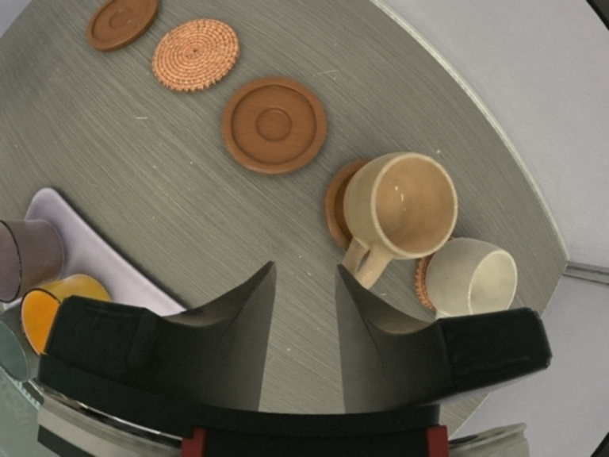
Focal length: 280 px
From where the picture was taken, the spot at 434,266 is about 10.9in away.
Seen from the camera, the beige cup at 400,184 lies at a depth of 11.3in.
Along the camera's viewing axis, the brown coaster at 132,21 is 9.3in out.
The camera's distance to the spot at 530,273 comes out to 14.0in.
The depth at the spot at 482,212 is 13.0in.
